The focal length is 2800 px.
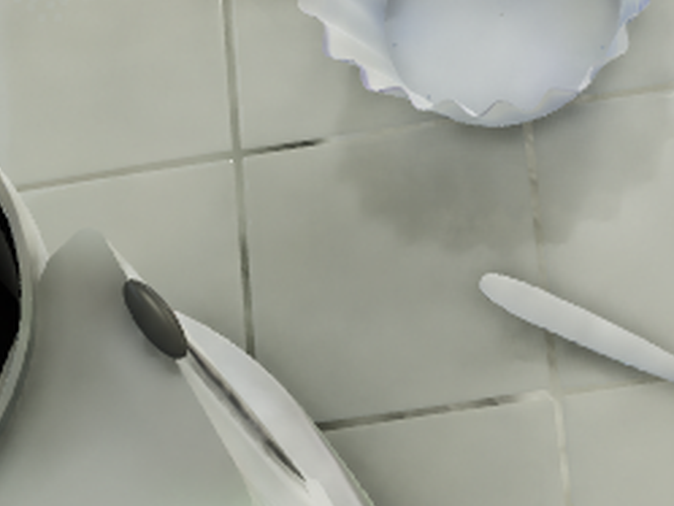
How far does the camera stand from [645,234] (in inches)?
40.48

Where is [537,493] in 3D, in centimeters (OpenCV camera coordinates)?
(7.2, 8.7, 100.4)

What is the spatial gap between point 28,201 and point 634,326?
244 millimetres

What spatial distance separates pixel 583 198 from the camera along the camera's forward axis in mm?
1038

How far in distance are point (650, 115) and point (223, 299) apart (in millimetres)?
175

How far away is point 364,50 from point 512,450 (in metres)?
0.159

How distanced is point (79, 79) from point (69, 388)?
1.272ft

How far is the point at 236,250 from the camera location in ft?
3.488

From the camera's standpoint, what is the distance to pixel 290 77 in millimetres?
1083

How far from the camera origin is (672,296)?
101.8 cm

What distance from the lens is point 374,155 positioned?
1.063 meters

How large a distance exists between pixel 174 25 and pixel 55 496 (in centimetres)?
41.0

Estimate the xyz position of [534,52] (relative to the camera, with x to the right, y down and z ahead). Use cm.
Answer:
(7.5, -7.6, 106.0)

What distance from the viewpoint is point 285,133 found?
107.5 centimetres

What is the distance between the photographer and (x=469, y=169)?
41.45 inches

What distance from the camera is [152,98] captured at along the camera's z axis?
1.093 meters

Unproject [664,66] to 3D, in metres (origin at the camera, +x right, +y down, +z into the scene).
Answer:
(0.123, -0.070, 1.049)
